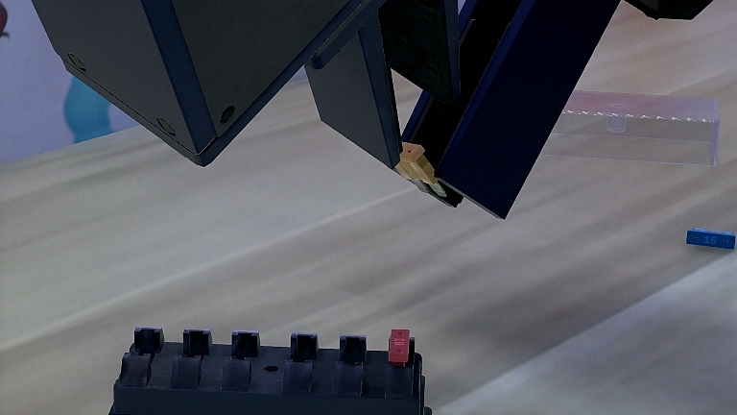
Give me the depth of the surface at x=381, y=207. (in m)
Around 0.739 meters.

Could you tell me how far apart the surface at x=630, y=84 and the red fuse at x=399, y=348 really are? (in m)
Around 0.461 meters.

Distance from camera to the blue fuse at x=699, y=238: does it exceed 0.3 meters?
Yes.

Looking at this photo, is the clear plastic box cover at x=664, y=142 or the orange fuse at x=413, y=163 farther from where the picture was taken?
The clear plastic box cover.

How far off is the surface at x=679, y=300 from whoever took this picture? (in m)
Around 0.648 meters.

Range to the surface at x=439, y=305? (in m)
Around 0.638 meters.

